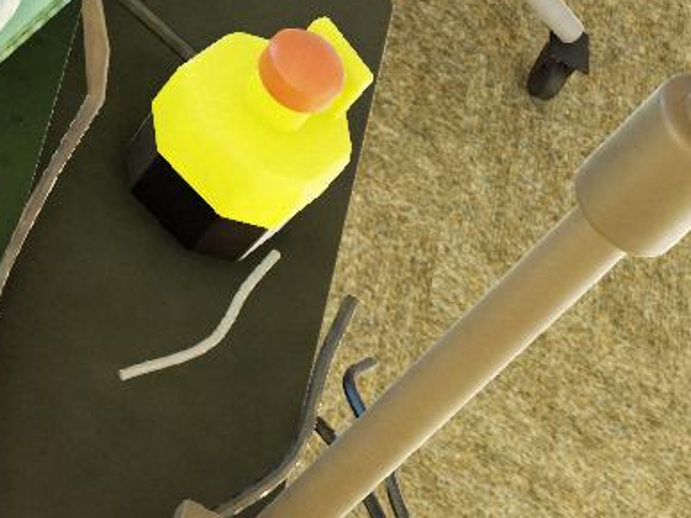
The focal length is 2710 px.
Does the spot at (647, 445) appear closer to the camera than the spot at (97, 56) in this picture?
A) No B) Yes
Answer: A
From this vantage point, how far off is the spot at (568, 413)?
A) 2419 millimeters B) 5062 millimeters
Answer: A
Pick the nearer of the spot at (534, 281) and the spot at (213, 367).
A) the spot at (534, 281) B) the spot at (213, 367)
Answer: A
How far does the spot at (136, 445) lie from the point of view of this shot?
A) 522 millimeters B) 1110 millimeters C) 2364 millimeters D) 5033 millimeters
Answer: B
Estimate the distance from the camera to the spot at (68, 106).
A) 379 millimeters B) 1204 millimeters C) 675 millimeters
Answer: B
